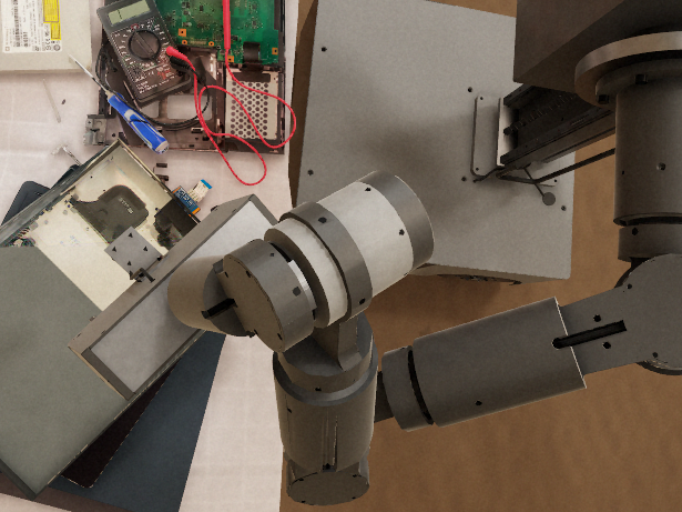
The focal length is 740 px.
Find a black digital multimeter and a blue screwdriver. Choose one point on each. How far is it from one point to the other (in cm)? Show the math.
Black digital multimeter: at (151, 47), depth: about 91.4 cm
Blue screwdriver: at (141, 121), depth: about 90.8 cm
Gap in the image plane: about 9.3 cm
Depth gap = 91.4 - 90.8 = 0.6 cm
Distance = sqrt(gap in the image plane^2 + depth gap^2) = sqrt(9.3^2 + 0.6^2) = 9.3 cm
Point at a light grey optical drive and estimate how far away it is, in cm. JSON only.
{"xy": [22, 20], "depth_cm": 90.8}
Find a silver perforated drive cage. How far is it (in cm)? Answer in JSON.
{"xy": [257, 106], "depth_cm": 95.7}
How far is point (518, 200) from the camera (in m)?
1.502
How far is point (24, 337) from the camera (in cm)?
79.3
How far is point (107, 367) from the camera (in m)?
0.472
